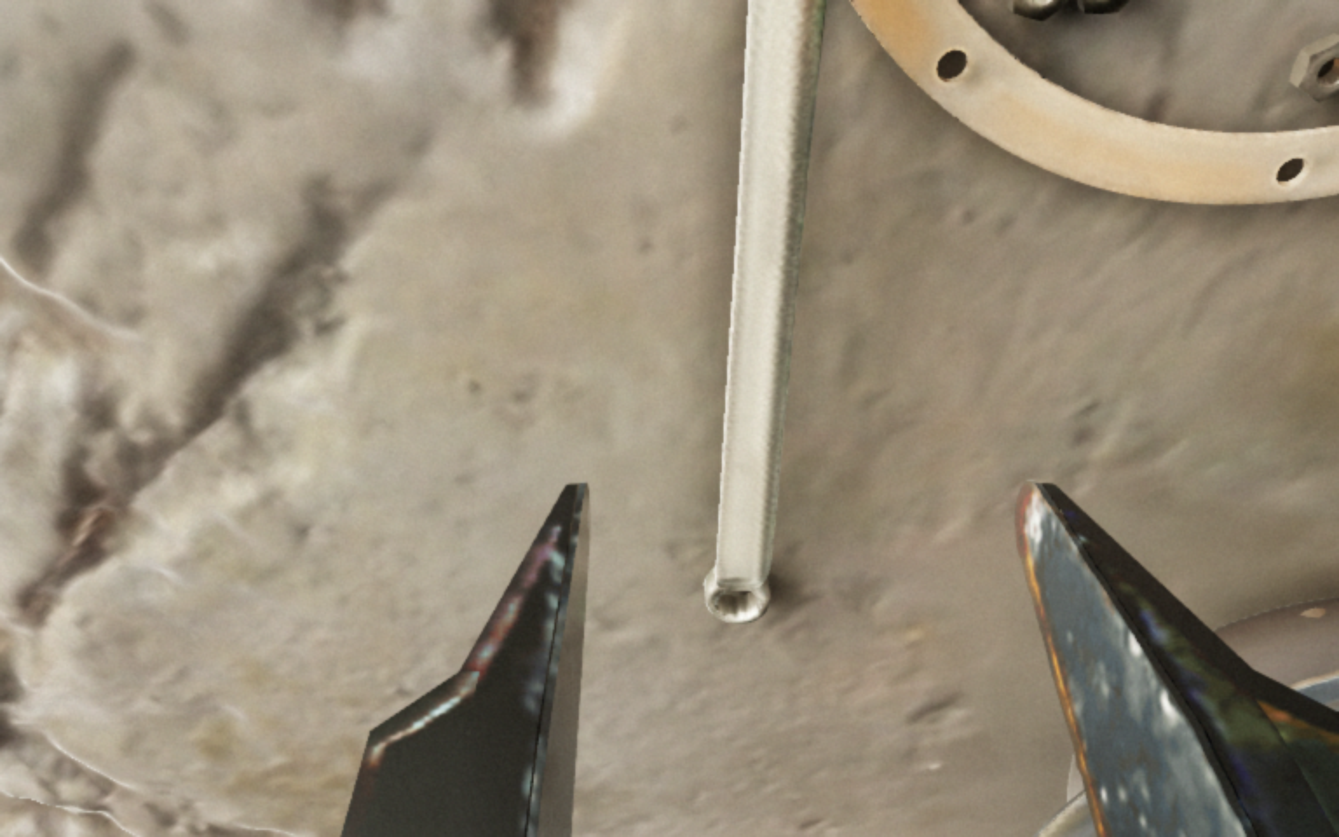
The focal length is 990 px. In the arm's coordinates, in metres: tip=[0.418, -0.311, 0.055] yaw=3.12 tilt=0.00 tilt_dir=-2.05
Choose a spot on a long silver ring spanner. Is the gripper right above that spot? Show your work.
Long silver ring spanner: at (748, 501)
Going straight down, the gripper lands at: (770, 287)
Error right in the image: about -0.001 m
Error up in the image: about -0.038 m
Image right, in the arm's axes = (cos(yaw), sin(yaw)) = (cos(3.12), sin(3.12)) = (-1.000, 0.022)
Image up, in the arm's axes = (-sin(yaw), cos(yaw)) = (-0.022, -1.000)
Move = error right * image right + error up * image up = -0.001 * (-1.000, 0.022) + (-0.038) * (-0.022, -1.000) = (0.002, 0.038) m
Goal = tip + move = (0.418, -0.311) + (0.002, 0.038) = (0.420, -0.273) m
Length of the move = sqrt(0.002^2 + 0.038^2) = 0.038 m
Lined up (within 0.02 m)? 0.038 >= 0.02, so no
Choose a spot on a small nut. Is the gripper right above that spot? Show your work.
Small nut: at (1313, 53)
Going straight down, the gripper lands at: (770, 287)
Error right in the image: about 0.067 m
Error up in the image: about 0.027 m
Image right, in the arm's axes = (cos(yaw), sin(yaw)) = (cos(3.12), sin(3.12)) = (-1.000, 0.022)
Image up, in the arm's axes = (-sin(yaw), cos(yaw)) = (-0.022, -1.000)
Move = error right * image right + error up * image up = 0.067 * (-1.000, 0.022) + 0.027 * (-0.022, -1.000) = (-0.068, -0.026) m
Goal = tip + move = (0.418, -0.311) + (-0.068, -0.026) = (0.350, -0.337) m
Length of the move = sqrt((-0.068)^2 + (-0.026)^2) = 0.073 m
Lined up (within 0.02 m)? 0.073 >= 0.02, so no
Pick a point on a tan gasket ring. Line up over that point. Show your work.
Tan gasket ring: at (1181, 161)
Going straight down, the gripper lands at: (770, 287)
Error right in the image: about 0.055 m
Error up in the image: about 0.013 m
Image right, in the arm's axes = (cos(yaw), sin(yaw)) = (cos(3.12), sin(3.12)) = (-1.000, 0.022)
Image up, in the arm's axes = (-sin(yaw), cos(yaw)) = (-0.022, -1.000)
Move = error right * image right + error up * image up = 0.055 * (-1.000, 0.022) + 0.013 * (-0.022, -1.000) = (-0.055, -0.012) m
Goal = tip + move = (0.418, -0.311) + (-0.055, -0.012) = (0.363, -0.323) m
Length of the move = sqrt((-0.055)^2 + (-0.012)^2) = 0.056 m
Lined up to begin with (within 0.02 m)? 0.056 >= 0.02, so no
